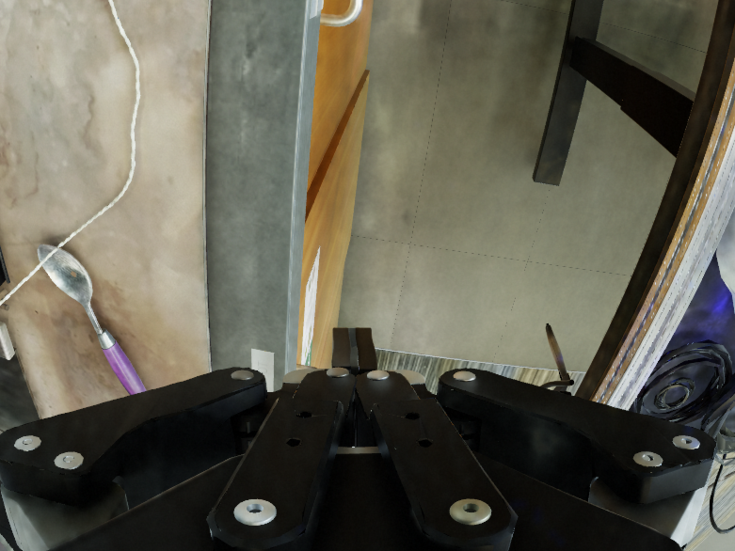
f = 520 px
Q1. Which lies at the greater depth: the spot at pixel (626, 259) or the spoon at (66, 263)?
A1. Farther: the spot at pixel (626, 259)

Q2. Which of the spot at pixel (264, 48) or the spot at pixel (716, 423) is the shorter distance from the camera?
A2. The spot at pixel (264, 48) is closer.

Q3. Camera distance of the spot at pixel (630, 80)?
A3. The depth is 628 millimeters.

